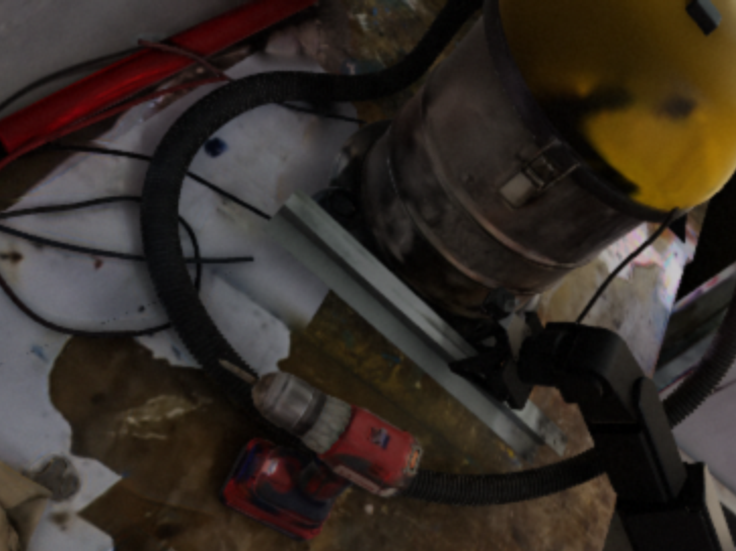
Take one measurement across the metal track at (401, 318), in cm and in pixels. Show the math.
Actual size ≈ 45.6 cm
Edges: (279, 207), (539, 445)
Size in pixels = sqrt((539 - 279)^2 + (445 - 207)^2) = 352 px
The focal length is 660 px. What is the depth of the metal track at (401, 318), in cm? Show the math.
Distance = focal length * actual size / size in pixels = 660 * 45.6 / 352 = 85.5 cm
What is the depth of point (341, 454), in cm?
55.7
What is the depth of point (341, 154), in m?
0.882
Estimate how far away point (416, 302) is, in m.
0.775
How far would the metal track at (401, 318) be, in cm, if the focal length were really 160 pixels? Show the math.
Distance = focal length * actual size / size in pixels = 160 * 45.6 / 352 = 20.7 cm
